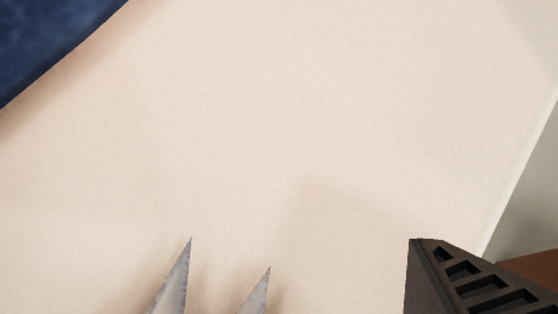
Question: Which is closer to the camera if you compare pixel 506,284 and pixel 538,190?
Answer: Pixel 506,284

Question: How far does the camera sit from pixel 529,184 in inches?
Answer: 40.4 inches

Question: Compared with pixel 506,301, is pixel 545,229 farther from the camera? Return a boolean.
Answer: True

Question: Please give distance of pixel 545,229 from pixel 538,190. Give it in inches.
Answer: 1.4 inches

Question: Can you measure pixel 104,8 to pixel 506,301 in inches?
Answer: 4.1 inches

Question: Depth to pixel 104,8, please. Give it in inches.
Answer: 8.3 inches

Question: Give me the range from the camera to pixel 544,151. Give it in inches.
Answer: 40.7 inches

